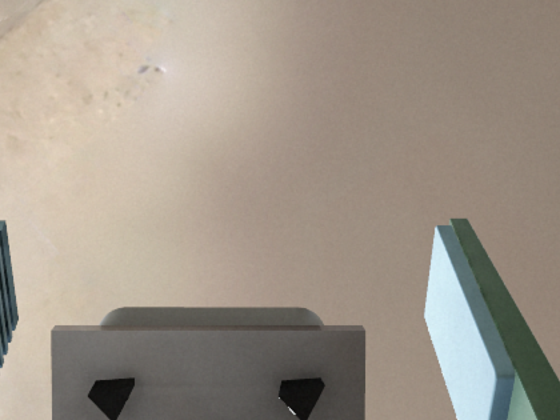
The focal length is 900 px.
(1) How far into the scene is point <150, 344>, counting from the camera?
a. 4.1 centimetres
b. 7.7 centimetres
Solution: b
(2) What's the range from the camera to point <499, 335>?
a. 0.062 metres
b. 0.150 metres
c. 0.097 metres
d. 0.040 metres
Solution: b
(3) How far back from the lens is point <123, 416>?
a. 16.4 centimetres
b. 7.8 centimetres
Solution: b
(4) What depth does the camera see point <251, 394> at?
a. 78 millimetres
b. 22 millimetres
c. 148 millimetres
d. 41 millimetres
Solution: a
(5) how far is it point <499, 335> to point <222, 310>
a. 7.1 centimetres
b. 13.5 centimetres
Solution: a
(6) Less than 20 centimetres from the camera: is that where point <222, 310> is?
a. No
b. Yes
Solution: b
